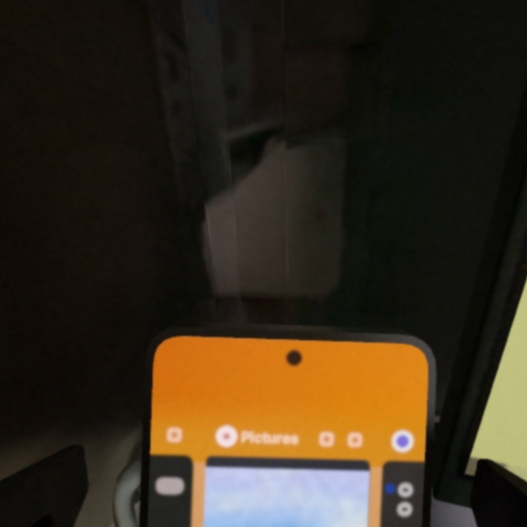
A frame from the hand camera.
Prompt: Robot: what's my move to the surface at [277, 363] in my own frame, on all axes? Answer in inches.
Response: 0.0 in to the left, 0.9 in up, 0.5 in forward

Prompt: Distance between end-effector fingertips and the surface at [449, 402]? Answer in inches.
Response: 2.9 in

